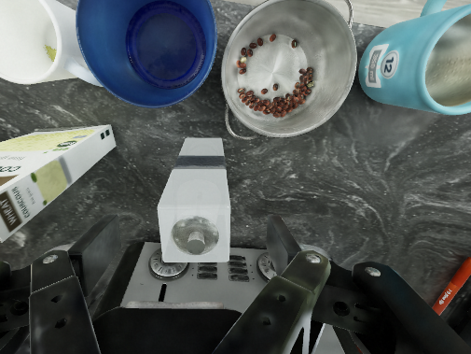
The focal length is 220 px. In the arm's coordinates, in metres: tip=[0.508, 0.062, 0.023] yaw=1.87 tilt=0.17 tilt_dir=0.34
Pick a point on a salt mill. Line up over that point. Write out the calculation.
Salt mill: pixel (201, 191)
Spot straight below the gripper: (196, 211)
Offset right in the picture: about 0.004 m
Offset up in the picture: about 0.012 m
Picture right, in the arm's axes = (cos(yaw), sin(yaw)) = (cos(1.87), sin(1.87)) = (-0.295, 0.956)
Picture up, in the arm's axes = (-sin(yaw), cos(yaw)) = (-0.956, -0.295)
Move = offset right * picture right + offset up * picture up = 0.004 * (-0.295, 0.956) + 0.012 * (-0.956, -0.295) = (-0.013, 0.000) m
New position = tip + move = (0.508, 0.062) + (-0.013, 0.000) = (0.495, 0.062) m
Length of the move = sqrt((-0.013)^2 + 0.000^2) = 0.013 m
Lined up already (within 0.02 m)? 0.013 < 0.02, so yes
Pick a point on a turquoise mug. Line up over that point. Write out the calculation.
Turquoise mug: pixel (422, 50)
Spot straight below the gripper: (196, 211)
Offset right in the picture: about 0.172 m
Offset up in the picture: about 0.105 m
Picture right, in the arm's axes = (cos(yaw), sin(yaw)) = (cos(1.87), sin(1.87)) = (-0.295, 0.956)
Picture up, in the arm's axes = (-sin(yaw), cos(yaw)) = (-0.956, -0.295)
Move = offset right * picture right + offset up * picture up = 0.172 * (-0.295, 0.956) + 0.105 * (-0.956, -0.295) = (-0.151, 0.133) m
New position = tip + move = (0.508, 0.062) + (-0.151, 0.133) = (0.357, 0.195) m
Length of the move = sqrt((-0.151)^2 + 0.133^2) = 0.201 m
Lined up already (within 0.02 m)? 0.201 >= 0.02, so no
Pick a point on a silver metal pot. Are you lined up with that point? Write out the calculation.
Silver metal pot: pixel (337, 67)
Spot straight below the gripper: (196, 211)
Offset right in the picture: about 0.135 m
Offset up in the picture: about 0.094 m
Picture right, in the arm's axes = (cos(yaw), sin(yaw)) = (cos(1.87), sin(1.87)) = (-0.295, 0.956)
Picture up, in the arm's axes = (-sin(yaw), cos(yaw)) = (-0.956, -0.295)
Move = offset right * picture right + offset up * picture up = 0.135 * (-0.295, 0.956) + 0.094 * (-0.956, -0.295) = (-0.130, 0.101) m
New position = tip + move = (0.508, 0.062) + (-0.130, 0.101) = (0.378, 0.163) m
Length of the move = sqrt((-0.130)^2 + 0.101^2) = 0.165 m
Lined up (within 0.02 m)? 0.165 >= 0.02, so no
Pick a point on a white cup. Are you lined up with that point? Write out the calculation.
White cup: pixel (2, 20)
Spot straight below the gripper: (196, 211)
Offset right in the picture: about -0.167 m
Offset up in the picture: about 0.130 m
Picture right, in the arm's axes = (cos(yaw), sin(yaw)) = (cos(1.87), sin(1.87)) = (-0.295, 0.956)
Picture up, in the arm's axes = (-sin(yaw), cos(yaw)) = (-0.956, -0.295)
Move = offset right * picture right + offset up * picture up = -0.167 * (-0.295, 0.956) + 0.130 * (-0.956, -0.295) = (-0.075, -0.198) m
New position = tip + move = (0.508, 0.062) + (-0.075, -0.198) = (0.433, -0.136) m
Length of the move = sqrt((-0.075)^2 + (-0.198)^2) = 0.212 m
Lined up (within 0.02 m)? 0.212 >= 0.02, so no
